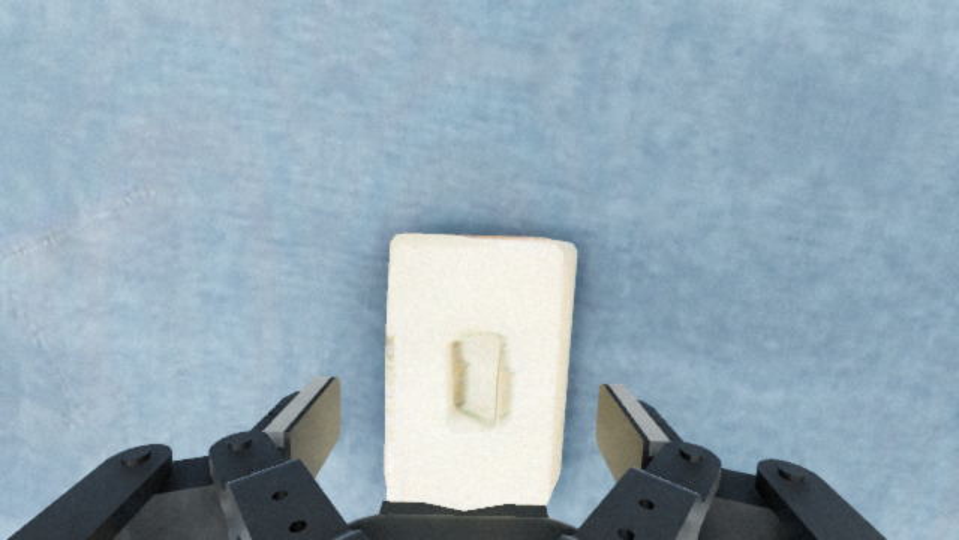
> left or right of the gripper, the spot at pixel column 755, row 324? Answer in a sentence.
I'm going with right.
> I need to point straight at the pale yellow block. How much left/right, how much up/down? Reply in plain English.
Needs 0.009 metres to the right and 0.008 metres up to point at the pale yellow block.
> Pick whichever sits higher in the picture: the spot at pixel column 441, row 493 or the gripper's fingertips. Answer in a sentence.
In the picture, the gripper's fingertips appear higher than the spot at pixel column 441, row 493.
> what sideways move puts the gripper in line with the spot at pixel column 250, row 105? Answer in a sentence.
I'd say 0.090 metres to the left.
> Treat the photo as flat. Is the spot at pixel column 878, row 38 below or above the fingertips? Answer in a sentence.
The spot at pixel column 878, row 38 appears above the fingertips in the photo.
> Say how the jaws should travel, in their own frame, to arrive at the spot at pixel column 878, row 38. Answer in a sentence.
I'd say 0.164 metres to the right, 0.133 metres up and 0.042 metres forward.
